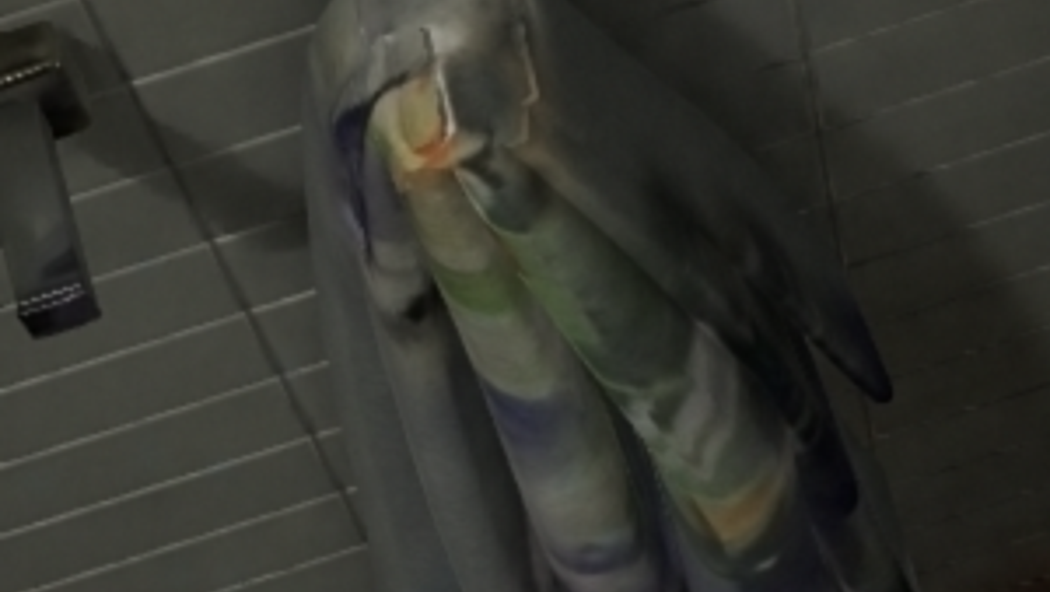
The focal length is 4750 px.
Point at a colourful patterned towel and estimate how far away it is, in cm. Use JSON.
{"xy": [586, 264], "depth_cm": 157.8}
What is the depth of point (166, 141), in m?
1.654
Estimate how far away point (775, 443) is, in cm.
176.1
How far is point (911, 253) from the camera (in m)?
1.976
